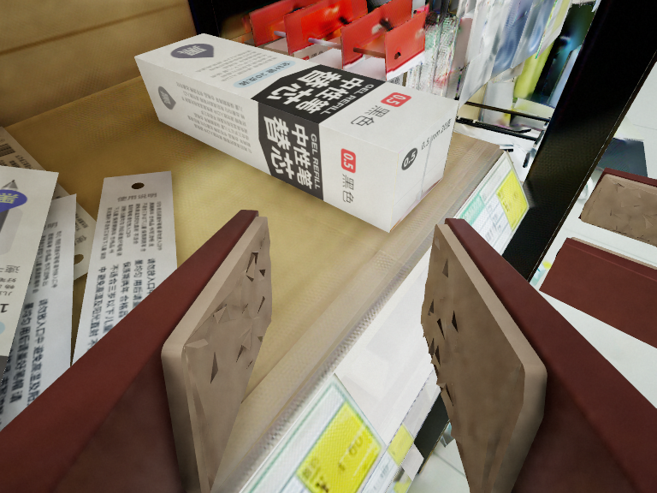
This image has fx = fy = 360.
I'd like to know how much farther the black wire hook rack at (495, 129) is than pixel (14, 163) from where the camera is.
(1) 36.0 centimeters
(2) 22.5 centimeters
1

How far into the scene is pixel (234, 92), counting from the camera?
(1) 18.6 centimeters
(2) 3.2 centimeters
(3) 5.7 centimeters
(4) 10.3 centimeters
1

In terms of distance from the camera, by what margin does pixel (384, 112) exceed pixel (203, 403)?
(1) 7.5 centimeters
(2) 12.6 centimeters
2

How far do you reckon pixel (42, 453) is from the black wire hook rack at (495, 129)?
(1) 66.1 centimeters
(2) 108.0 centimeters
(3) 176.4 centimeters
1

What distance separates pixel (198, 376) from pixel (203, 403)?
0.4 centimeters

